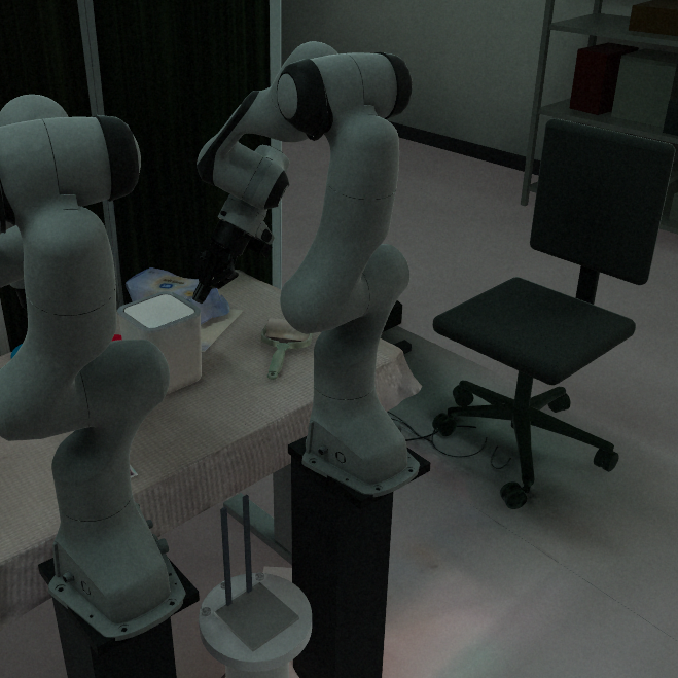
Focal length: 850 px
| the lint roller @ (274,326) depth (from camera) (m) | 1.97 |
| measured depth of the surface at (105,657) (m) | 1.32 |
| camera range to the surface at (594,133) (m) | 2.54 |
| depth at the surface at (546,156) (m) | 2.68 |
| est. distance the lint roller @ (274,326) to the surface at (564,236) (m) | 1.18 |
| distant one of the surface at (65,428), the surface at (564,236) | surface at (564,236) |
